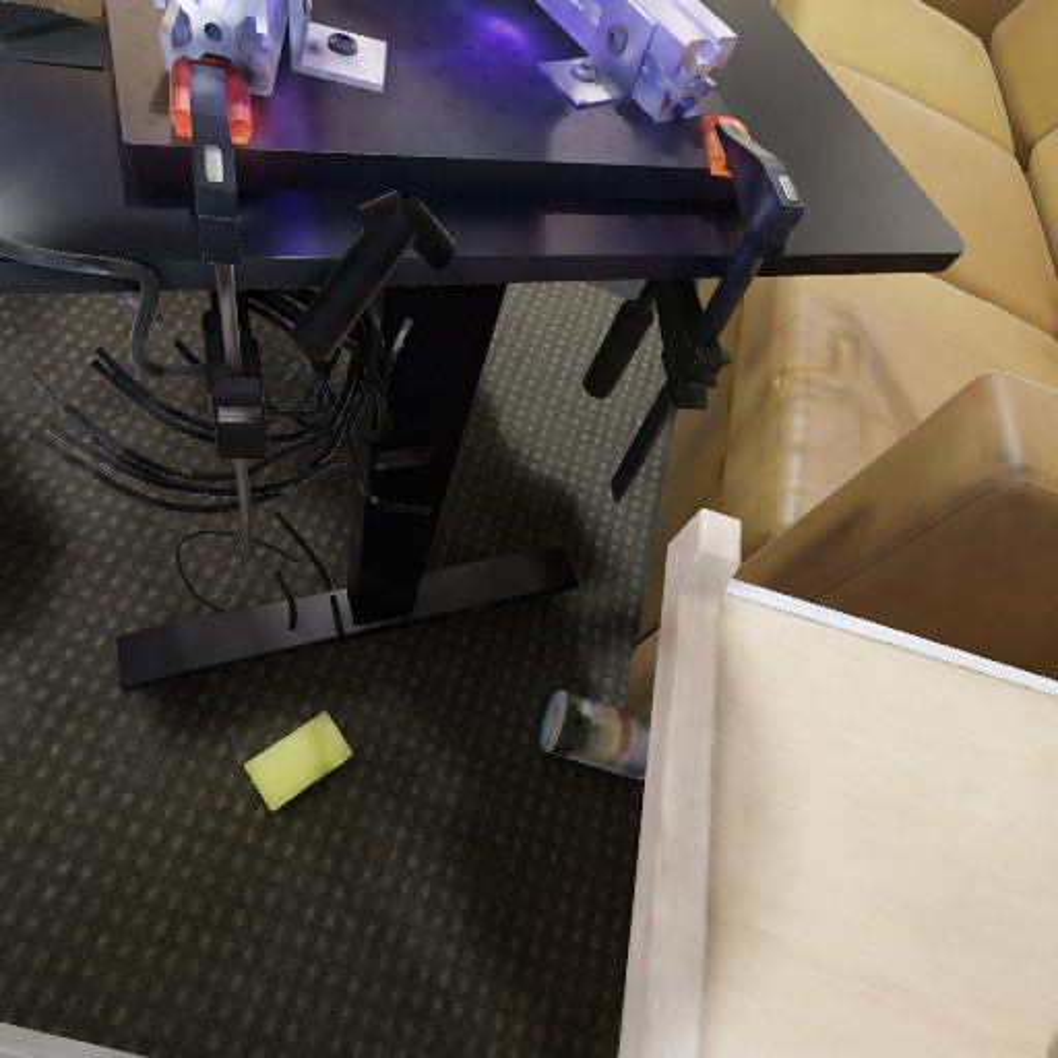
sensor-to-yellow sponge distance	0.820 metres
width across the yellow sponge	0.069 metres
